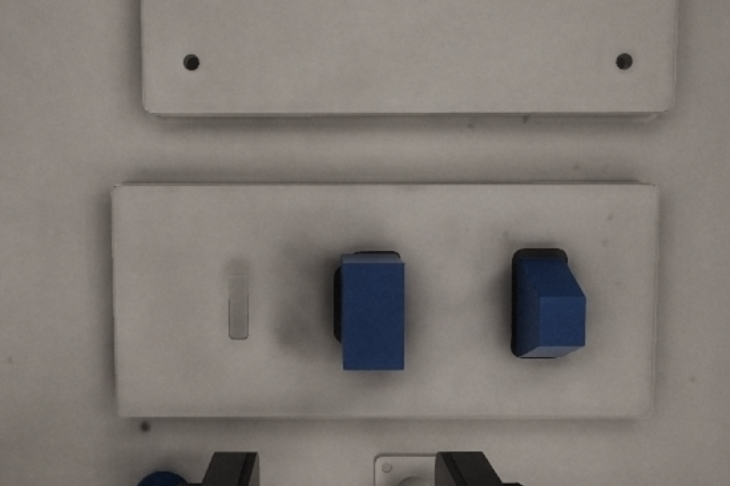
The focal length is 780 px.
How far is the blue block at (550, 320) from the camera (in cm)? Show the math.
True span ≈ 2.1 cm
Endpoints: (550, 356), (552, 257)
Span in pixels = √((552 − 550)² + (356 − 257)²) = 99 px
Distance = focal length × true span / span in pixels = 780 × 2.1 / 99 = 16.5 cm
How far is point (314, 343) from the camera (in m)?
0.168
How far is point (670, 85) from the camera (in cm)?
16.3
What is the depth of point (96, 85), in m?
0.172
